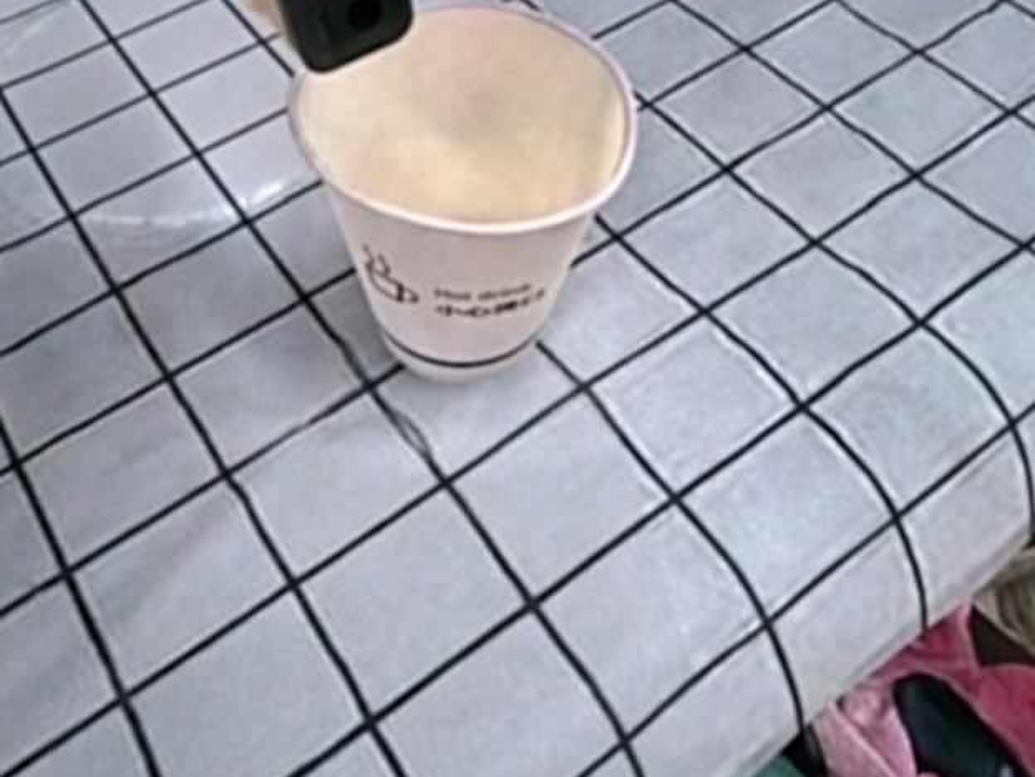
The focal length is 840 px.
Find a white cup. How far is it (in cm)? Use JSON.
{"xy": [415, 185], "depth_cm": 24.9}
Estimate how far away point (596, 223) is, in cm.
27.8
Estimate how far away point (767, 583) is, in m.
0.216
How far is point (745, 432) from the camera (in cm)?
23.4
